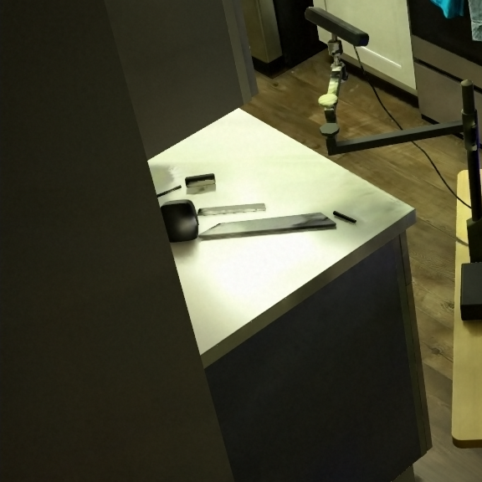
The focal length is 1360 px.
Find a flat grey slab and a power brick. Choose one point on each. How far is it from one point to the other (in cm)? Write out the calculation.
Flat grey slab: at (266, 227), depth ≈ 299.6 cm
Power brick: at (474, 274), depth ≈ 302.1 cm
Difference in the image plane ≈ 46.8 cm
Depth difference = 302.1 - 299.6 = 2.5 cm
Total distance = √(difference in the image plane² + depth difference²) = √(46.8² + 2.5²) = 46.9 cm
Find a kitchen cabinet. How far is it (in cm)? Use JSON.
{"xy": [415, 338], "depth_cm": 326.8}
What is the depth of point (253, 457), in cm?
301.0
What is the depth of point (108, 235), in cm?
226.6
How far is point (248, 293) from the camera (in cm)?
284.7
